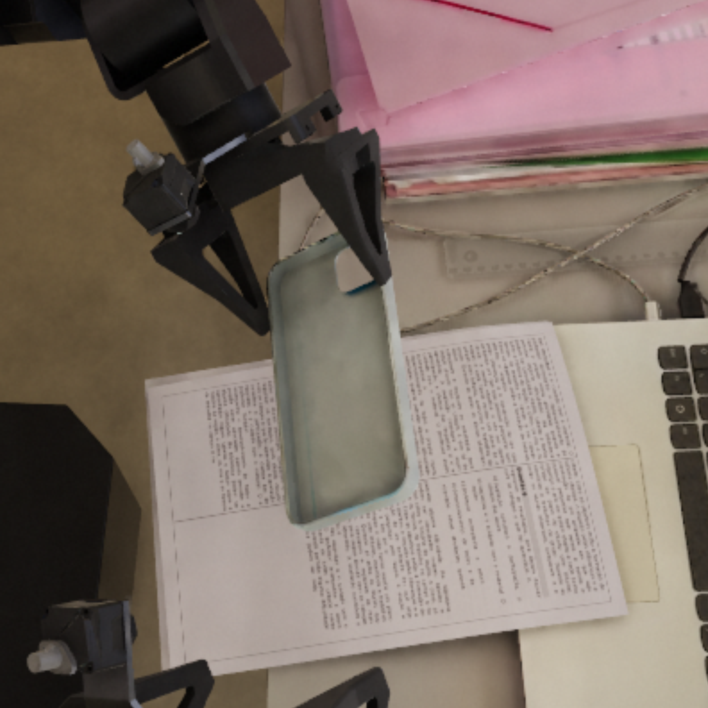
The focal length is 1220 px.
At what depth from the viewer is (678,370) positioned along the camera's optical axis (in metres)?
0.859

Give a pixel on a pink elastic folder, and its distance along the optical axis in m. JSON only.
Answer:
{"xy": [435, 36], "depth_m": 0.867}

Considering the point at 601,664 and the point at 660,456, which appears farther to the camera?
the point at 660,456

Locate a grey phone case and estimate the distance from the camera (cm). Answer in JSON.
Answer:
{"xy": [322, 378], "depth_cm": 66.8}

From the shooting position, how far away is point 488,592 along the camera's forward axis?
793mm

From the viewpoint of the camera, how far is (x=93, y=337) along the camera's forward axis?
168.3 centimetres

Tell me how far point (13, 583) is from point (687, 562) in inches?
30.67

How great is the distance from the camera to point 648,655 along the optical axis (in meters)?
0.783

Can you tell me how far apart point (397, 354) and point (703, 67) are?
0.406 meters

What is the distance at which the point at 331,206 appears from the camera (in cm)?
61.3

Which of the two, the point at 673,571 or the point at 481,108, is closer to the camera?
the point at 673,571

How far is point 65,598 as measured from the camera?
1303 millimetres

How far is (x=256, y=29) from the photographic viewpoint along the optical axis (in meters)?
0.625

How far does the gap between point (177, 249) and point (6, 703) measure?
2.598 ft

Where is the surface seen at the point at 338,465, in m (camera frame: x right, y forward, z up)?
(-0.008, 0.643, -0.059)

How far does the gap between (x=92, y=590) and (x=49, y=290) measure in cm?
55.2

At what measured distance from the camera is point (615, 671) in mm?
780

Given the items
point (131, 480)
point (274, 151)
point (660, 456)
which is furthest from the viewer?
point (131, 480)

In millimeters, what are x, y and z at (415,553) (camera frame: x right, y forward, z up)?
(40, 808, -131)
